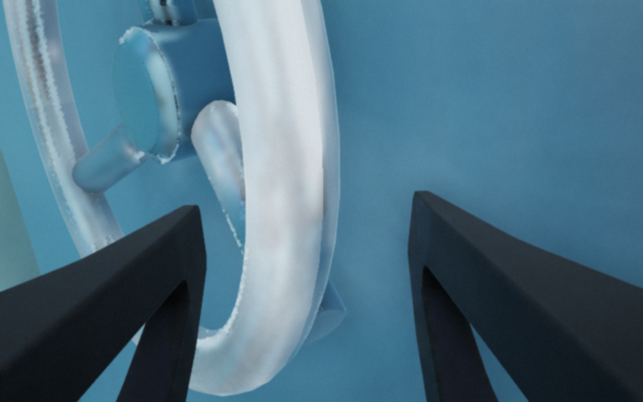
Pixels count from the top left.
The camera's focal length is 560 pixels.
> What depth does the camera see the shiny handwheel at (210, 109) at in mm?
About 158 mm from the camera.
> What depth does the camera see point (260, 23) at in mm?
About 91 mm from the camera.
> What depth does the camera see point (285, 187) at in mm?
About 99 mm from the camera.
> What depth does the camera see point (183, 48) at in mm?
About 156 mm from the camera.
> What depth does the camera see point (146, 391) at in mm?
About 85 mm from the camera.
